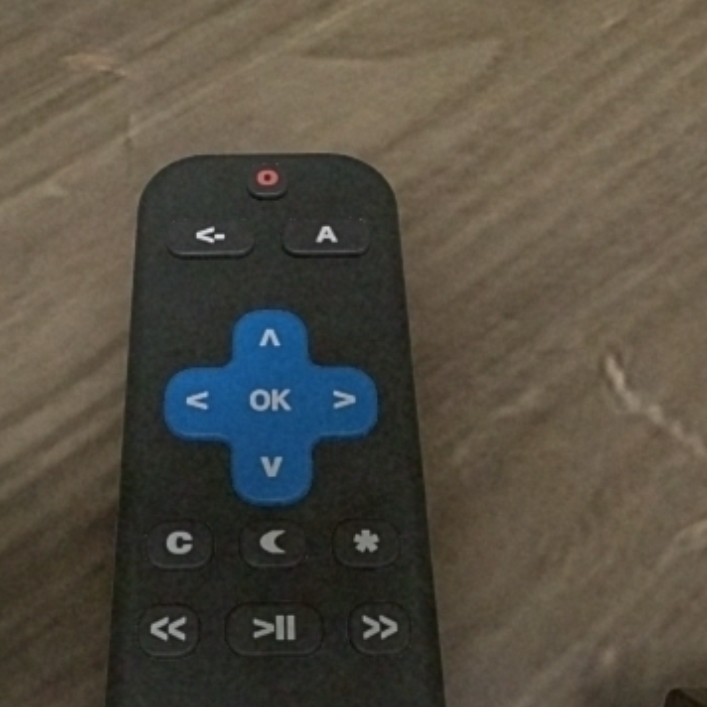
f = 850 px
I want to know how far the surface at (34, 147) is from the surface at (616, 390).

11.1 cm

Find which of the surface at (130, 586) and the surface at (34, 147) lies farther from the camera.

The surface at (34, 147)

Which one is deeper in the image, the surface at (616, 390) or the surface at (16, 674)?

The surface at (616, 390)

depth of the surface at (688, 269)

15.4 cm

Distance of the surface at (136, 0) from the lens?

17.4 cm

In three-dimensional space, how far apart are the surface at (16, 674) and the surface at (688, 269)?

12.6 cm

